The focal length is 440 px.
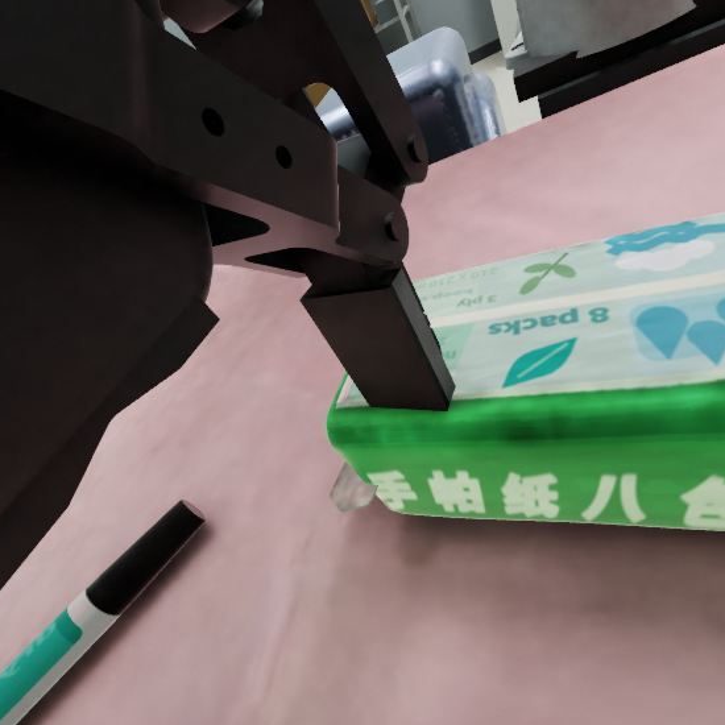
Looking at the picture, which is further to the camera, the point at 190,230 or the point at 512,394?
the point at 512,394

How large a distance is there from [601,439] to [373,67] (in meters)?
0.079

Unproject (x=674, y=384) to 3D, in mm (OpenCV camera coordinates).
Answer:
(58, 4, 75)

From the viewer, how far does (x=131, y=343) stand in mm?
45

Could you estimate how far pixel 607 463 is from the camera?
86 millimetres

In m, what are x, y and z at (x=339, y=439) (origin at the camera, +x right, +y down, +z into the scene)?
(-0.005, 0.020, 0.116)

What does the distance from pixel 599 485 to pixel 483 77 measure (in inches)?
27.82

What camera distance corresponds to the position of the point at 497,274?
124 mm

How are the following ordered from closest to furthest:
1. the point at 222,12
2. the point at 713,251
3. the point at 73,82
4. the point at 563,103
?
the point at 73,82
the point at 222,12
the point at 713,251
the point at 563,103

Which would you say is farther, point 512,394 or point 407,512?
point 407,512

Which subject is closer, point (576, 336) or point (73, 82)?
point (73, 82)

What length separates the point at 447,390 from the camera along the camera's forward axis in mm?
98

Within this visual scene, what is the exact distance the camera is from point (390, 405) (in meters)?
0.107

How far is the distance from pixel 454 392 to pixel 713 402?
0.165 ft

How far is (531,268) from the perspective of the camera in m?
0.118

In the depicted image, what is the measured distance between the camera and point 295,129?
0.054 metres

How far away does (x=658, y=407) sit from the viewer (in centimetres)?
7.5

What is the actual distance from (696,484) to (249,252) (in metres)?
0.096

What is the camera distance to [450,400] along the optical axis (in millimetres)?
99

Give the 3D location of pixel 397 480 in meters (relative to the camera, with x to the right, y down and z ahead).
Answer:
(0.010, 0.033, 0.121)

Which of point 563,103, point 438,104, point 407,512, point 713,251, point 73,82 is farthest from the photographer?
point 438,104

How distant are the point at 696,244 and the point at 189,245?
0.107 meters

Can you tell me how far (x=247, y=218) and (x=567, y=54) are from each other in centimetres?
37.8
